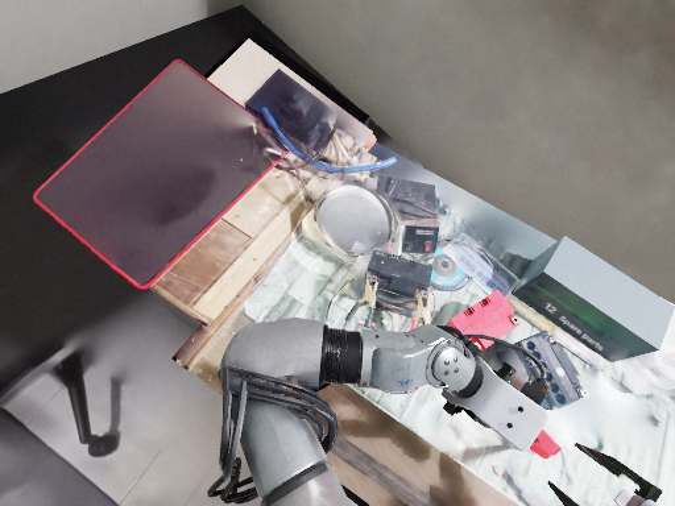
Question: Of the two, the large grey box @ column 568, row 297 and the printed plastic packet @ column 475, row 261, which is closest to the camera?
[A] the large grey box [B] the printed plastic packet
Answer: [A] the large grey box

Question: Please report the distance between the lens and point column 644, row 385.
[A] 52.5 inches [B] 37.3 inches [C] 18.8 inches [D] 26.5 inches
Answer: [D] 26.5 inches

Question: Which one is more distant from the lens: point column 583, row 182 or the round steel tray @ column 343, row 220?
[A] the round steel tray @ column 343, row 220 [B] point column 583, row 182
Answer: [B] point column 583, row 182

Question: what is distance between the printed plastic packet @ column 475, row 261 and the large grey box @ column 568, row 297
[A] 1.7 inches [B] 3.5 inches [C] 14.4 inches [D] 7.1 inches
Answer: [D] 7.1 inches

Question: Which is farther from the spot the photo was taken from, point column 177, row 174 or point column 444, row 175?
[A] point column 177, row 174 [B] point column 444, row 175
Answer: [B] point column 444, row 175

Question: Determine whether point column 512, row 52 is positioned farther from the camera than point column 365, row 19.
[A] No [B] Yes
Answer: [A] No

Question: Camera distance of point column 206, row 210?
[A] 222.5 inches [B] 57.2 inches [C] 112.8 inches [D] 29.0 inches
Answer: [D] 29.0 inches

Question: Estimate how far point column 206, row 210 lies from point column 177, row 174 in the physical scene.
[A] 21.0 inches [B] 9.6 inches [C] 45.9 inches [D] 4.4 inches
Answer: [D] 4.4 inches

